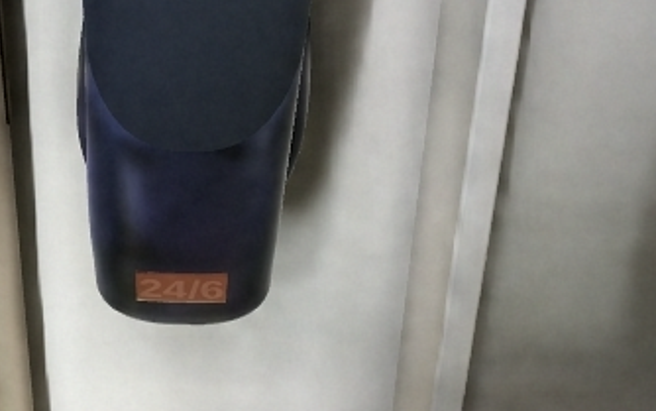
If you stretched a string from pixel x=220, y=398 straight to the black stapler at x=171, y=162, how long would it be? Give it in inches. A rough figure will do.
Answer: About 4 in.
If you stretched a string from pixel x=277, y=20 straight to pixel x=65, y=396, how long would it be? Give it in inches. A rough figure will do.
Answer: About 5 in.
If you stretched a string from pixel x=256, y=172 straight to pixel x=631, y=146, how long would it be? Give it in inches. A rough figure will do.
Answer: About 4 in.
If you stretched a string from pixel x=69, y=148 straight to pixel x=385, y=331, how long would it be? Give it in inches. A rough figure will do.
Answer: About 3 in.
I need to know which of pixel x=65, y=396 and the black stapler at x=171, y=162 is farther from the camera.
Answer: Pixel x=65, y=396.
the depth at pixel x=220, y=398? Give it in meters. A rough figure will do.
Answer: About 0.29 m.
